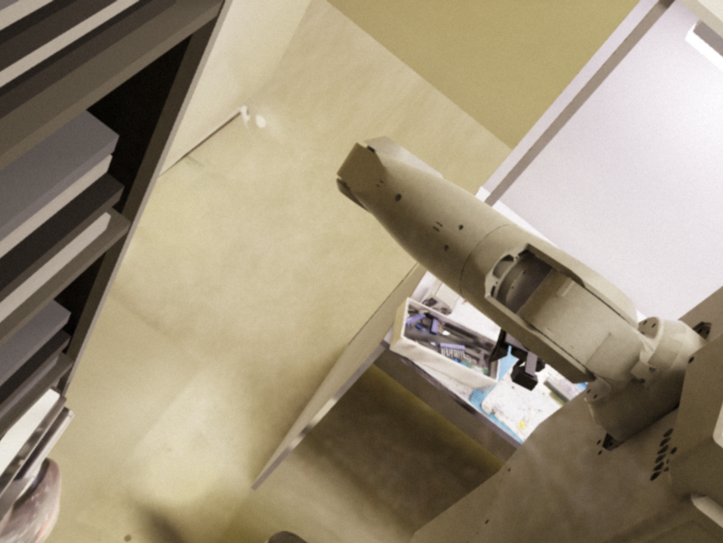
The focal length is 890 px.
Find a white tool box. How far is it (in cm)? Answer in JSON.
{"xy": [477, 348], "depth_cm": 178.6}
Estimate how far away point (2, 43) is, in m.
0.564
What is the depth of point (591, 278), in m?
0.991
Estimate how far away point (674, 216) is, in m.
1.945
